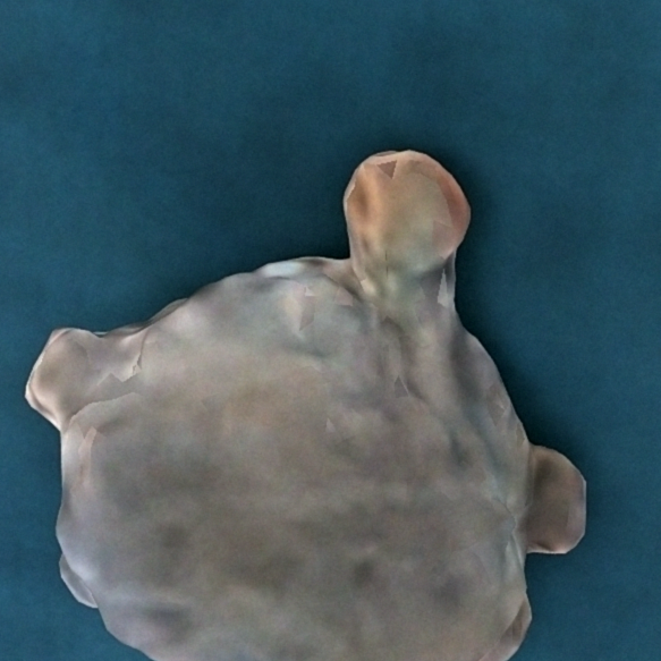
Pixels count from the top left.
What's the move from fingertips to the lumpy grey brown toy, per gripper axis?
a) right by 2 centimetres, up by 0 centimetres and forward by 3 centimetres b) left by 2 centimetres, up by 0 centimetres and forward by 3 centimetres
b
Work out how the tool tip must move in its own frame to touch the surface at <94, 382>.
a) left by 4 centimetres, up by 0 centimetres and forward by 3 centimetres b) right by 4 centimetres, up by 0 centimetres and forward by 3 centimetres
a
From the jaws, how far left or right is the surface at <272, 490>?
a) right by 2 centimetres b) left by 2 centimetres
b
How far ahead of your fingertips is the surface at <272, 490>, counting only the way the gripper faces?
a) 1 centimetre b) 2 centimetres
b
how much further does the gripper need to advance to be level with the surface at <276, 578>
2 centimetres
